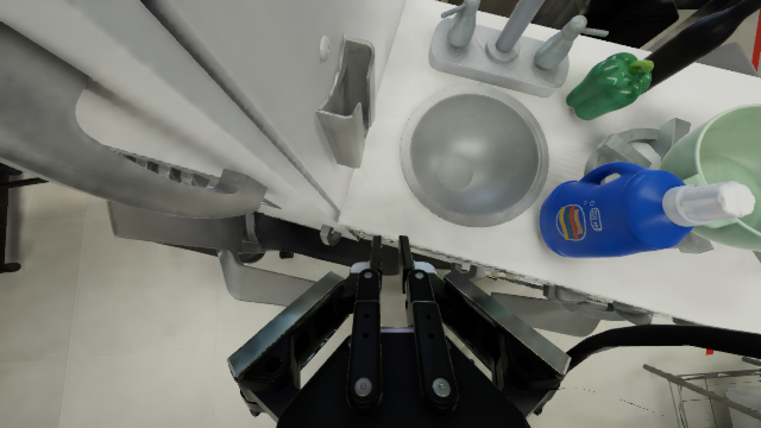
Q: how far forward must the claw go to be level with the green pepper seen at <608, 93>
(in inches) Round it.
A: 4 in
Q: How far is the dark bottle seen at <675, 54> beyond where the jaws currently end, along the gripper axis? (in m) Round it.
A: 0.13 m
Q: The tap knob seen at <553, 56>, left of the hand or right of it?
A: right
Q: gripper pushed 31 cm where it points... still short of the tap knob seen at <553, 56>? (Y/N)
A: N
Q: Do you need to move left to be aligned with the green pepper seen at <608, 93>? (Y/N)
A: N
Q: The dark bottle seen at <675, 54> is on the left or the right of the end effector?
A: right
